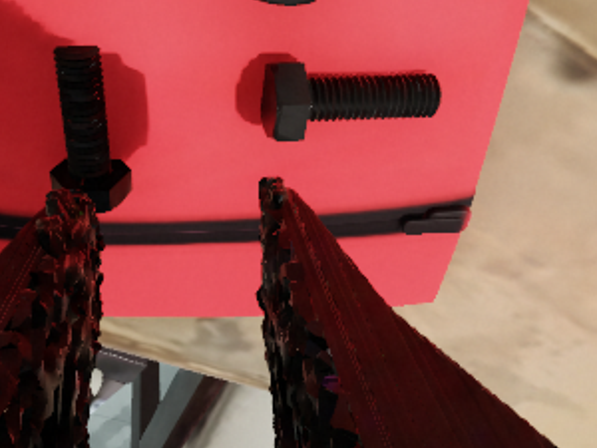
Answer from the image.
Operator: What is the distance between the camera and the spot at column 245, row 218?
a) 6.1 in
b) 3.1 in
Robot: a)
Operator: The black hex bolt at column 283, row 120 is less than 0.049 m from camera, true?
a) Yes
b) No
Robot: b)
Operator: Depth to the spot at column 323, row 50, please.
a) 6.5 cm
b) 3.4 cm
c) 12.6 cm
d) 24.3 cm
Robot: c)
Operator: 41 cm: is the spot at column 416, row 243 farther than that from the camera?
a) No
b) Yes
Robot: a)
